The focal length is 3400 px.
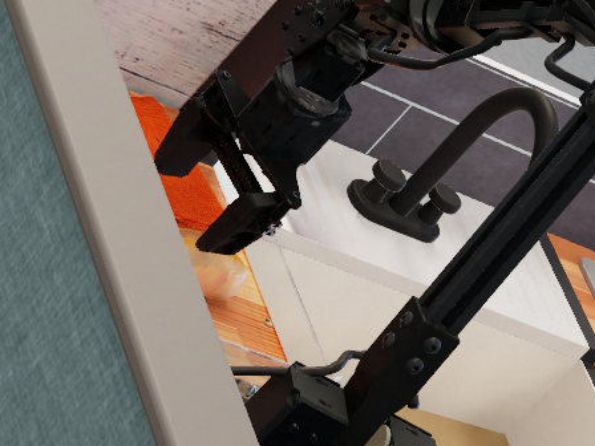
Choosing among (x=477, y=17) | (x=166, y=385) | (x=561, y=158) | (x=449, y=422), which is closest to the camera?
(x=166, y=385)

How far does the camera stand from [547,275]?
2.311m

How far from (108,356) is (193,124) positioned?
70.2 centimetres

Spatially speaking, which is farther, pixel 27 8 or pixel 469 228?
pixel 469 228

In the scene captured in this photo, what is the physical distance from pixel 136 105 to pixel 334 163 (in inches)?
7.31

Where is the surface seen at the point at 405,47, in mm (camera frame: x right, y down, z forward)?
(59, -95, 1846)

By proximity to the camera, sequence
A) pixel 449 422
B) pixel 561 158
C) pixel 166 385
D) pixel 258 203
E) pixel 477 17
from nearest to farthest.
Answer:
1. pixel 166 385
2. pixel 561 158
3. pixel 477 17
4. pixel 258 203
5. pixel 449 422

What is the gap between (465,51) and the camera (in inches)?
68.21

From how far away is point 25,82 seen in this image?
1.342m

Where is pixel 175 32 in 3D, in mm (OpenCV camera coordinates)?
(-74, -117, 2081)

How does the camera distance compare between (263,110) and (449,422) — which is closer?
(263,110)

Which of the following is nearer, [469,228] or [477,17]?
[477,17]

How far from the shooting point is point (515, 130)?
228.6cm

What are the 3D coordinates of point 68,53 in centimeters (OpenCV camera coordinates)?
(-9.1, -6.7, 135.4)

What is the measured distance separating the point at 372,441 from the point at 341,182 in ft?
1.727

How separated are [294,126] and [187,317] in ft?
2.118

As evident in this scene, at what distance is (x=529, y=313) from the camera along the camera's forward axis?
2250 mm

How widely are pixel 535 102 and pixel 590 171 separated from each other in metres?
0.506

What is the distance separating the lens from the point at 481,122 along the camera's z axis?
7.120ft

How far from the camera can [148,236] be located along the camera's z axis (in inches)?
50.80

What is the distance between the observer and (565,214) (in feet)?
7.743

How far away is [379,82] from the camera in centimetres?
221.7

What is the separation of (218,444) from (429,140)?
1.067m
